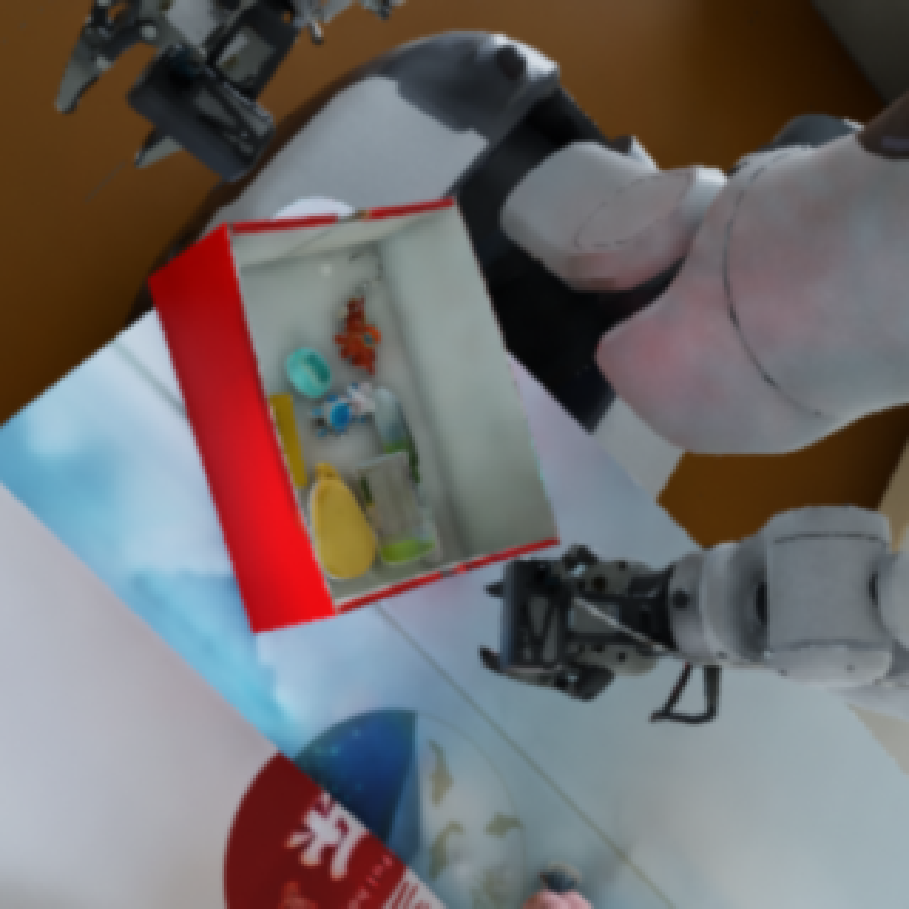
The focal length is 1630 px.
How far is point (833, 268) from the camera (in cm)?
118.4
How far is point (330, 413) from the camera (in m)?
1.201
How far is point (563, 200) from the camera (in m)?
1.627
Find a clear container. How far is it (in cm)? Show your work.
Position in the image: (399, 487)
Endpoints: (377, 457), (404, 539)
Size in pixels = sqrt((404 - 377)^2 + (539 - 457)^2) = 86 px
Real size: about 6.3 cm
Distance from the camera = focal length * real size / size in pixels = 1630 * 6.3 / 86 = 119.4 cm
